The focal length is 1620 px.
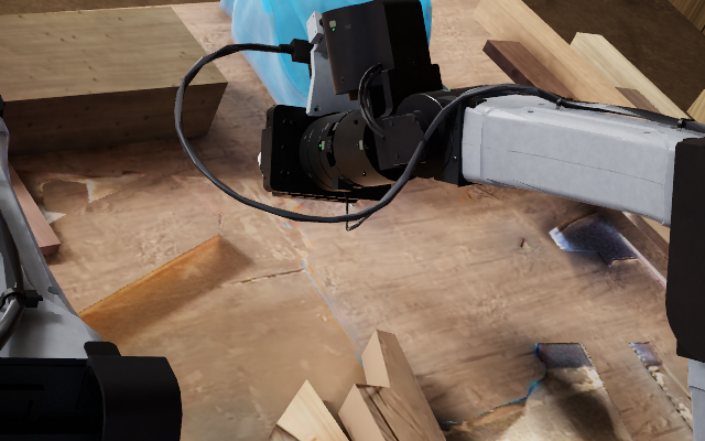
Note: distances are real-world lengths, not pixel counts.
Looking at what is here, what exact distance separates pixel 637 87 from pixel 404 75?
0.670m

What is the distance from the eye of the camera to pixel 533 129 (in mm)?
1014

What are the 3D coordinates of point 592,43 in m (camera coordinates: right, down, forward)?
(0.261, -0.193, 1.764)

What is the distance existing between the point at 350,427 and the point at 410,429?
0.048 m

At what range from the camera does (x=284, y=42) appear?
1.435 m

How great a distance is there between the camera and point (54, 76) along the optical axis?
1338mm

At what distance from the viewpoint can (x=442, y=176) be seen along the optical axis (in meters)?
1.067

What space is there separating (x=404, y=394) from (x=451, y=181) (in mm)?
245

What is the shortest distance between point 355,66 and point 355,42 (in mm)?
17

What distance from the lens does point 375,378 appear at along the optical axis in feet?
4.182

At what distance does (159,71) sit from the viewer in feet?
4.597

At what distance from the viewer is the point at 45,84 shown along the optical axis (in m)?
1.325

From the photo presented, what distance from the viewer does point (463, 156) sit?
1.053 metres

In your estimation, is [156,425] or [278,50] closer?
[156,425]

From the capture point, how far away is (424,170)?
1.077 meters

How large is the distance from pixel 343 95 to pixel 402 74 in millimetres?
117

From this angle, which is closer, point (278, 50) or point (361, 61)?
point (361, 61)

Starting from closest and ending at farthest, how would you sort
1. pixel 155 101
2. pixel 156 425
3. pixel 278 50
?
pixel 156 425 < pixel 278 50 < pixel 155 101

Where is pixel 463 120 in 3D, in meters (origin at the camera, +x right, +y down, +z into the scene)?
(0.072, -0.064, 1.048)

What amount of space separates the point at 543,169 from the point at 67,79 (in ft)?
1.611

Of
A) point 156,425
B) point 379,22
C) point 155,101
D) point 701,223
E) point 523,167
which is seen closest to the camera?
point 156,425

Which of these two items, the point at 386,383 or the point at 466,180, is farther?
the point at 386,383

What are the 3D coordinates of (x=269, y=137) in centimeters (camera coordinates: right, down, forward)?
(-6.2, -6.2, 120.5)
